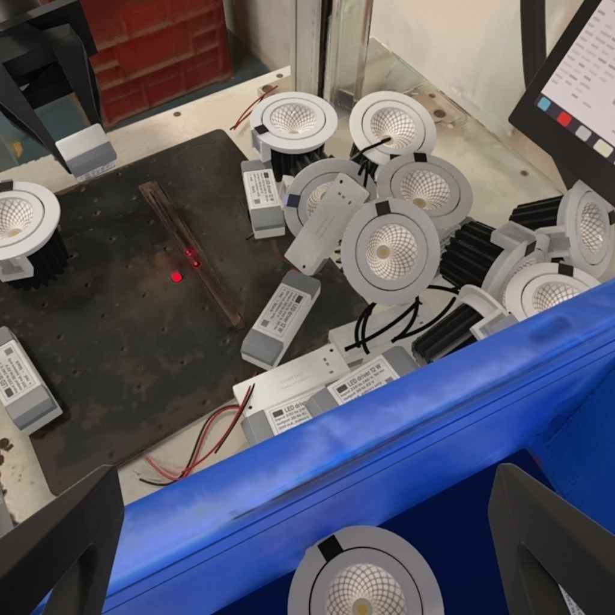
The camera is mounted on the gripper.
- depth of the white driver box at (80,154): 0.34 m
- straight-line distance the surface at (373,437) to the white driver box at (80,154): 0.26 m
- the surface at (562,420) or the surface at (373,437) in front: The surface at (373,437)
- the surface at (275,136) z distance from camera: 0.52 m
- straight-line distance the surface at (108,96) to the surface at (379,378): 1.66 m
